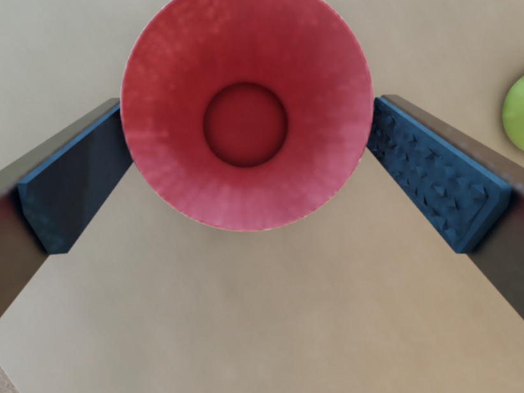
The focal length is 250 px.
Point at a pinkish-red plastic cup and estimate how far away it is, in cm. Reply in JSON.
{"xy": [232, 69], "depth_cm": 13.4}
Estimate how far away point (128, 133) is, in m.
0.077
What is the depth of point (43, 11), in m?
0.156
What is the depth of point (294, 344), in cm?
16.8
